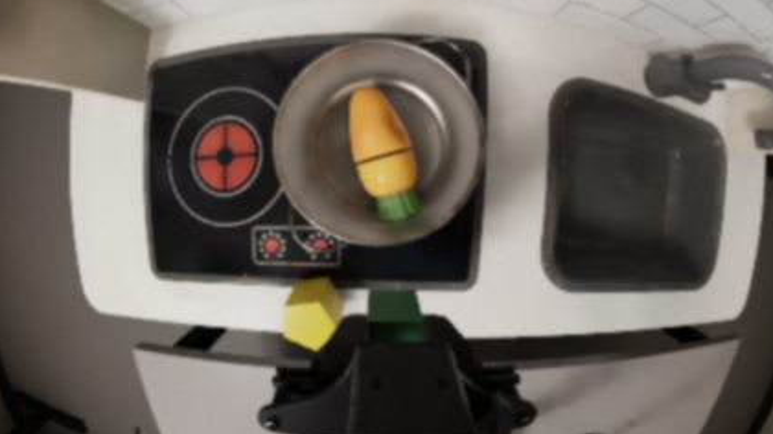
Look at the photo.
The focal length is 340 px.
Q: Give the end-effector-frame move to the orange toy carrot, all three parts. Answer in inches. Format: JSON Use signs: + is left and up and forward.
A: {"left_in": 0.1, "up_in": 2.7, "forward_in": 2.2}
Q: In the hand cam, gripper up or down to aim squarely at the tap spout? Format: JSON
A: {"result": "up"}
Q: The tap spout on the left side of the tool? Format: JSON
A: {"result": false}
